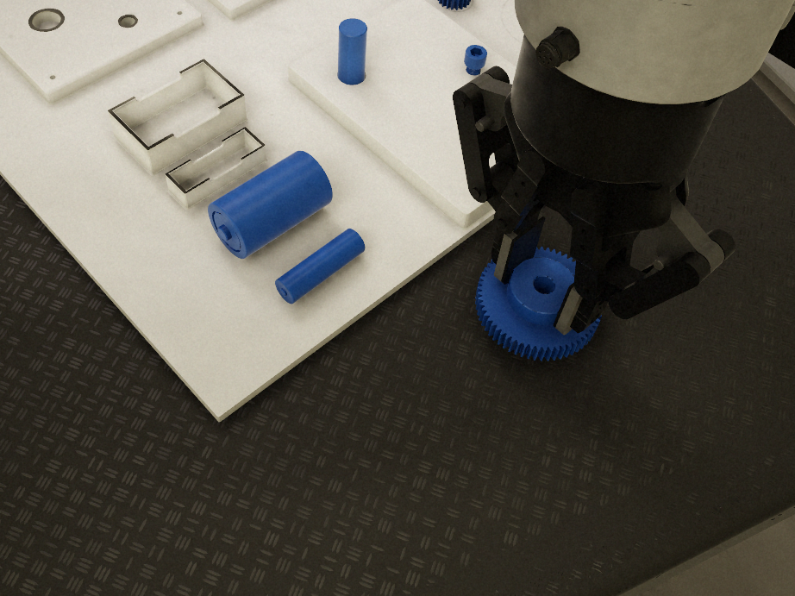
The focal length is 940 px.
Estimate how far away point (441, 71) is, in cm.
56.2
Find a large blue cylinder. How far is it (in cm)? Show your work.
Pixel: (249, 203)
Endpoints: (218, 237), (323, 169)
Apparent size = √((323 - 218)² + (237 - 169)²) = 125 px
Actual size ≈ 6.4 cm
Distance = focal length × actual size / apparent size = 940 × 6.4 / 125 = 48.1 cm
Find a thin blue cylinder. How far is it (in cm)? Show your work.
Pixel: (317, 271)
Endpoints: (280, 294), (360, 237)
Apparent size = √((360 - 280)² + (294 - 237)²) = 98 px
Actual size ≈ 5.2 cm
Distance = focal length × actual size / apparent size = 940 × 5.2 / 98 = 49.9 cm
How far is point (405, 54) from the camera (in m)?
0.57
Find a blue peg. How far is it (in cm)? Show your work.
Pixel: (351, 68)
Endpoints: (350, 85), (353, 18)
Apparent size = √((353 - 350)² + (85 - 18)²) = 67 px
Actual size ≈ 4.0 cm
Distance = focal length × actual size / apparent size = 940 × 4.0 / 67 = 56.1 cm
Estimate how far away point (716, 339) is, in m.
0.48
